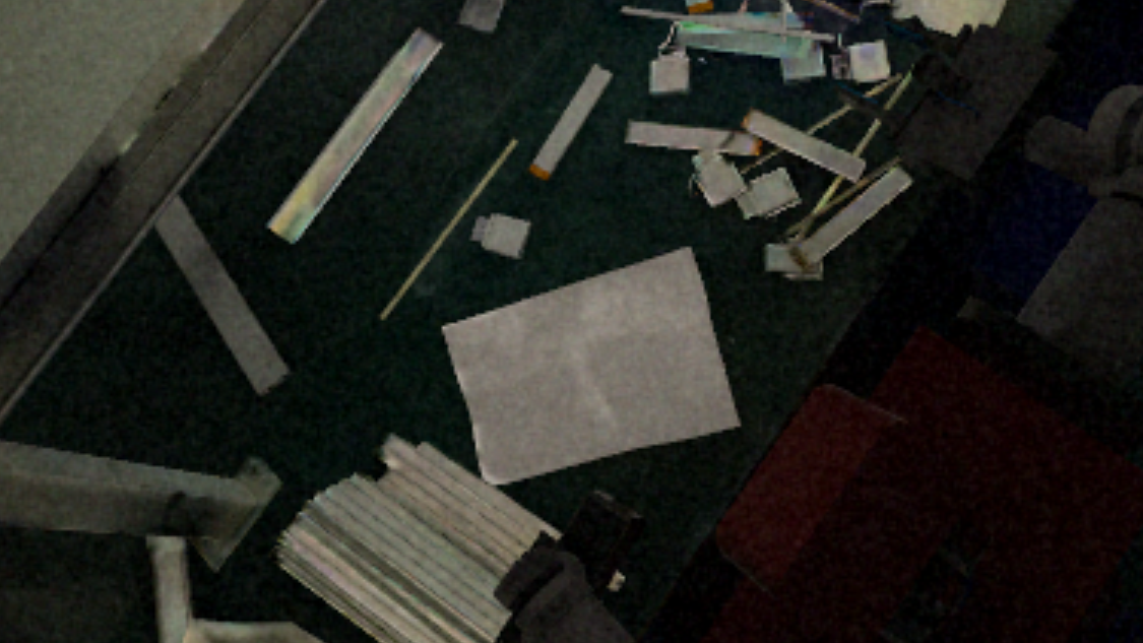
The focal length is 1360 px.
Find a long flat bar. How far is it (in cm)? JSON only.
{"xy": [324, 184], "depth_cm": 149.9}
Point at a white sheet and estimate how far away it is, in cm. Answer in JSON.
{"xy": [589, 379], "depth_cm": 139.9}
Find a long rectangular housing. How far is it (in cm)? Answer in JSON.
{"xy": [486, 489], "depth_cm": 134.9}
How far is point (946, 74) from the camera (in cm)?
124.3
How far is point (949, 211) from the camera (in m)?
1.842
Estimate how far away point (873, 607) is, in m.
0.667
